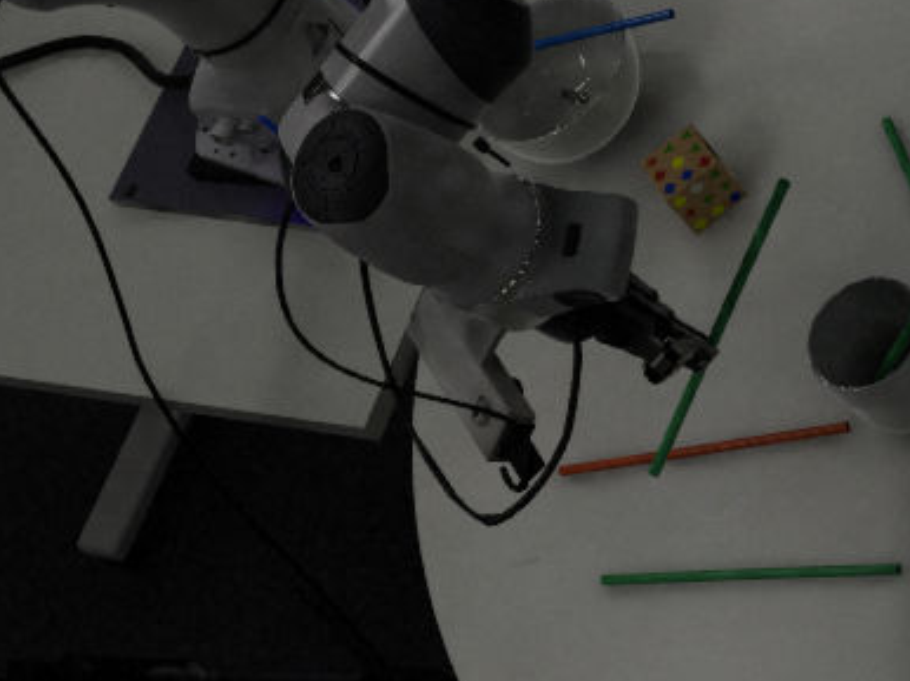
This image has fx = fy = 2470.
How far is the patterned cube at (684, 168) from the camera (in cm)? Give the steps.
True size ≈ 7.3 cm
Edge pixels: (664, 144), (721, 214)
Apparent size = √((721 - 664)² + (214 - 144)²) = 90 px
Depth = focal length × true size / apparent size = 2470 × 7.3 / 90 = 200.3 cm
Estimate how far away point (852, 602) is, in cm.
175.3
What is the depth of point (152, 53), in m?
2.467
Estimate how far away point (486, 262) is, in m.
1.474
